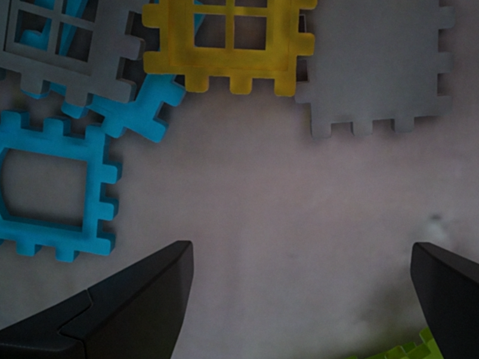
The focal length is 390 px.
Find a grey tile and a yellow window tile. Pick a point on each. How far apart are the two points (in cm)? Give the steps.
Grey tile: at (122, 3), depth ≈ 12.0 cm
Yellow window tile: at (281, 41), depth ≈ 12.4 cm
Difference across the image ≈ 5.0 cm
Depth difference = 12.4 - 12.0 = 0.4 cm
Total distance = √(difference across the image² + depth difference²) = √(5.0² + 0.4²) = 5.0 cm
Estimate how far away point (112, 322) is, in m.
0.06
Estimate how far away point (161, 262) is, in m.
0.09
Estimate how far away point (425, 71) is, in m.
0.13
